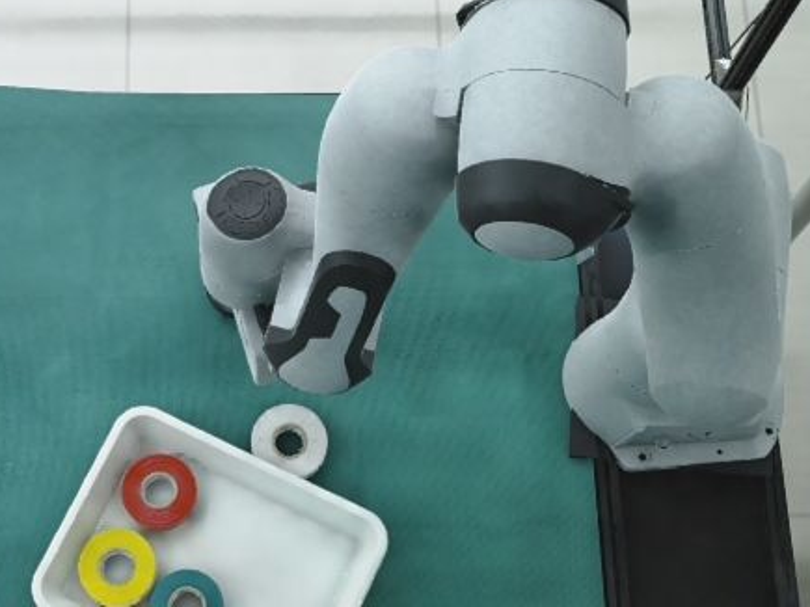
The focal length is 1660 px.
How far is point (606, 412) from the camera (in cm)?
163.3
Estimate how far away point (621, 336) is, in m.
1.51
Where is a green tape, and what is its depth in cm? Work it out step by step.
Pixel: (203, 581)
Endpoints: (154, 588), (219, 588)
Apparent size = 219 - 154 = 65 px
Physical size ~ 6.3 cm
Depth = focal length * physical size / apparent size = 1660 * 6.3 / 65 = 160.9 cm
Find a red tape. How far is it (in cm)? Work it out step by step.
Pixel: (133, 488)
Endpoints: (159, 452), (159, 530)
Apparent size = 530 - 452 = 78 px
Physical size ~ 7.7 cm
Depth = focal length * physical size / apparent size = 1660 * 7.7 / 78 = 163.9 cm
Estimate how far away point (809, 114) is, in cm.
262.7
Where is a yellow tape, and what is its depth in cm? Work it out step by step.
Pixel: (144, 581)
Endpoints: (78, 567), (156, 567)
Apparent size = 156 - 78 = 78 px
Physical size ~ 7.6 cm
Depth = focal length * physical size / apparent size = 1660 * 7.6 / 78 = 161.7 cm
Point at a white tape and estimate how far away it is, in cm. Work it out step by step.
Pixel: (278, 423)
Endpoints: (257, 420), (325, 454)
Apparent size = sqrt((325 - 257)**2 + (454 - 420)**2) = 76 px
Physical size ~ 7.6 cm
Depth = focal length * physical size / apparent size = 1660 * 7.6 / 76 = 166.0 cm
